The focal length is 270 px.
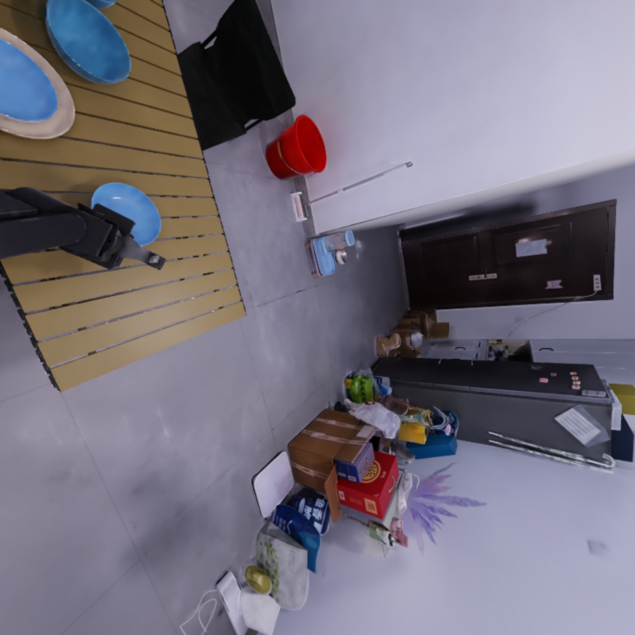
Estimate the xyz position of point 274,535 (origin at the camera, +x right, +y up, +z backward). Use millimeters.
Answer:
(-228, -1146, -1446)

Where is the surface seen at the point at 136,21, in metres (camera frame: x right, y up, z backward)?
(-0.458, 0.746, -0.694)

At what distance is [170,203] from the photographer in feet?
2.441

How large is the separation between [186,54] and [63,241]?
104.7cm

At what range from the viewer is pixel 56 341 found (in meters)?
0.546

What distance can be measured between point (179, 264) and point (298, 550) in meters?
1.546

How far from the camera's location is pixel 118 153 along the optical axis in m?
0.649

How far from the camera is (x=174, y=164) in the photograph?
2.482 feet

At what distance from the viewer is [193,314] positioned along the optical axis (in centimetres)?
78.3

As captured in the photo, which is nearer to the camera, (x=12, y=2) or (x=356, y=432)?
(x=12, y=2)

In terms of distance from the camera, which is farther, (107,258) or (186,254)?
(186,254)

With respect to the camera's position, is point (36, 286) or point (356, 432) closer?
point (36, 286)

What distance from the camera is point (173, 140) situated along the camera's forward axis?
758 millimetres

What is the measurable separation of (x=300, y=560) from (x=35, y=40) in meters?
2.056

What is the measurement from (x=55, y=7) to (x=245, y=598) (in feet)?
7.018

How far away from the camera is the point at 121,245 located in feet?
1.685

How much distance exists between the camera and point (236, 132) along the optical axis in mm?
1167

